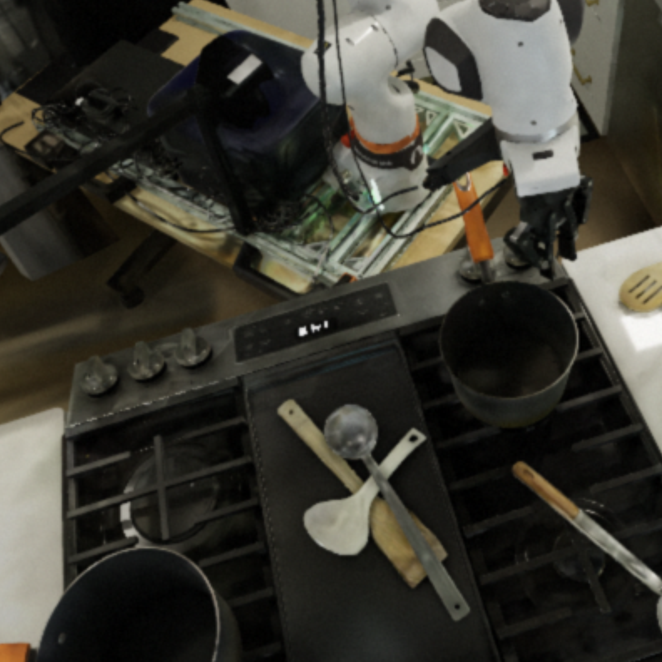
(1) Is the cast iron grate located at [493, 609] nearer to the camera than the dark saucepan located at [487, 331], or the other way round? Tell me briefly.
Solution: The cast iron grate is closer.
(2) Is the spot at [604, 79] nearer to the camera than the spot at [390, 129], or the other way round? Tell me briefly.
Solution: The spot at [390, 129] is closer.
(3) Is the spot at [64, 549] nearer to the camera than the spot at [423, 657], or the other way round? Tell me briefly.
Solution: The spot at [423, 657] is closer.
